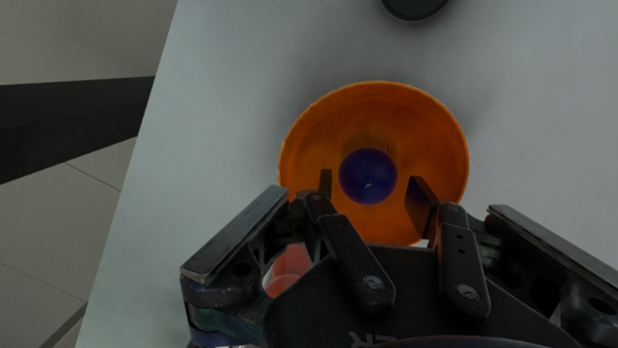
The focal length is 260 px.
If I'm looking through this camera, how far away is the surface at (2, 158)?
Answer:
16.2 inches
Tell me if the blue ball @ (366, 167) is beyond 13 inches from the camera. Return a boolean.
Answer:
false
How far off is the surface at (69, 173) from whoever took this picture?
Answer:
43.9 inches
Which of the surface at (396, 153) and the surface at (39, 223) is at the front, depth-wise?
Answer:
the surface at (396, 153)
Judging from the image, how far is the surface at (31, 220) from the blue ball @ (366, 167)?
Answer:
68.2 inches
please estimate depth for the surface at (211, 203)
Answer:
9.5 inches
